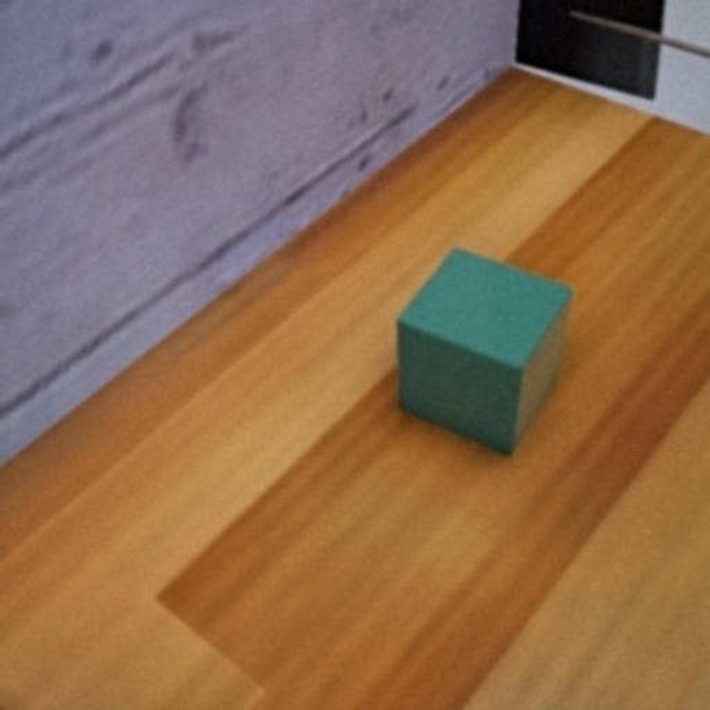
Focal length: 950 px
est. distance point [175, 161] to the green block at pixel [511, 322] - 8.3 centimeters
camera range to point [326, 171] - 26.2 centimeters
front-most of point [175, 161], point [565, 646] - point [565, 646]
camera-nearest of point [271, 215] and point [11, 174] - point [11, 174]
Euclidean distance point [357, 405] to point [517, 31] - 15.7 centimeters
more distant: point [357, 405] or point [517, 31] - point [517, 31]
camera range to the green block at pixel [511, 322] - 19.4 centimeters
